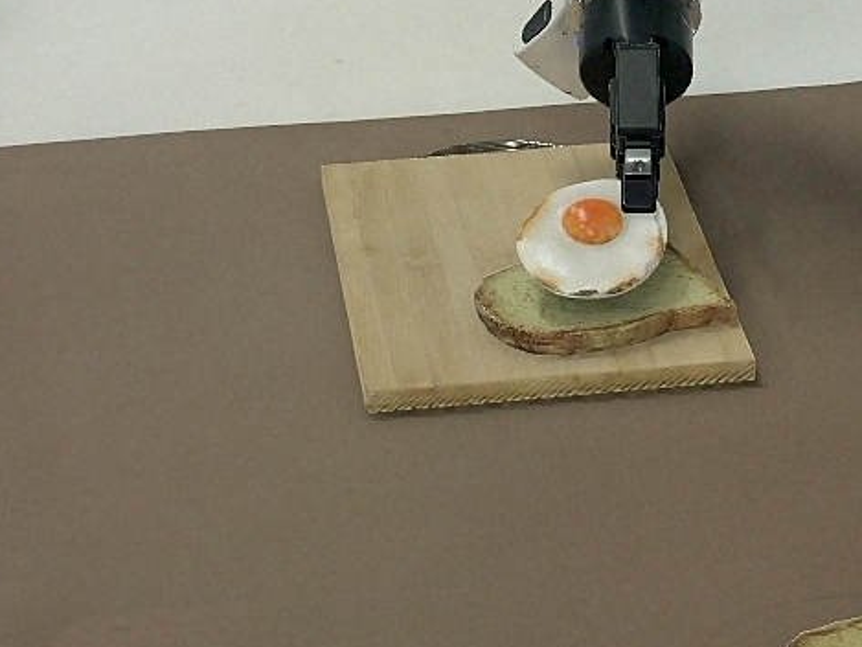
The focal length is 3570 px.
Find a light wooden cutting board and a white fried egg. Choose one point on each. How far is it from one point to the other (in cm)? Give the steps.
Light wooden cutting board: at (434, 239), depth ≈ 233.4 cm
White fried egg: at (572, 232), depth ≈ 221.6 cm
Gap across the image ≈ 9.0 cm
Depth gap = 233.4 - 221.6 = 11.8 cm
Distance = √(gap across the image² + depth gap²) = √(9.0² + 11.8²) = 14.8 cm
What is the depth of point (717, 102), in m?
2.566
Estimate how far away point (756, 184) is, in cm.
243.8
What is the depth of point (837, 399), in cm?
216.3
